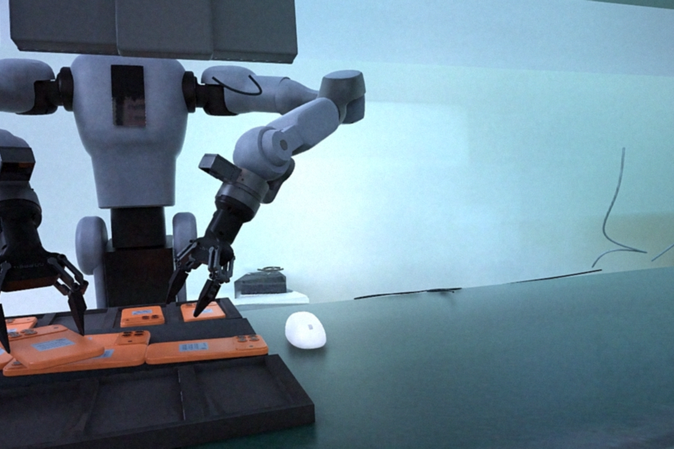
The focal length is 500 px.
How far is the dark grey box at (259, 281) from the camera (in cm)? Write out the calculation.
Real size: about 21.6 cm
Opposite edges: (234, 284), (285, 278)
Size in pixels = sqrt((285 - 234)^2 + (284 - 278)^2) = 51 px
Distance from the camera = focal length * real size / size in pixels = 500 * 21.6 / 51 = 211.8 cm
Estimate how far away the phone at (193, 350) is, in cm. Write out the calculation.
Real size: about 16.1 cm
Opposite edges: (146, 354), (266, 344)
Size in pixels = sqrt((266 - 146)^2 + (354 - 344)^2) = 120 px
Distance from the camera = focal length * real size / size in pixels = 500 * 16.1 / 120 = 67.1 cm
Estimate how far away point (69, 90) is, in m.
1.14
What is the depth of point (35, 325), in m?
0.97
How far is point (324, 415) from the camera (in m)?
0.53
